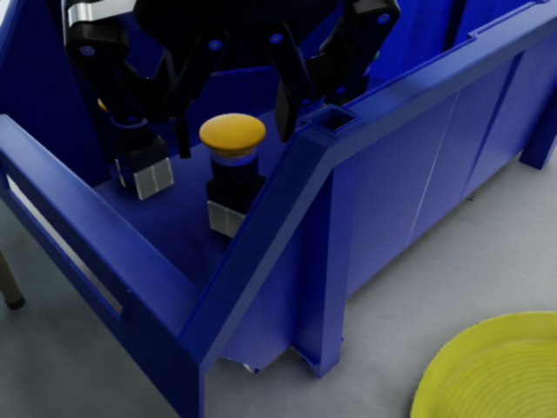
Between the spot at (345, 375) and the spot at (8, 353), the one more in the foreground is the spot at (345, 375).
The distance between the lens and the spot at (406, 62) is 47.7cm.
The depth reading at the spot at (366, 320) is 30.1cm.
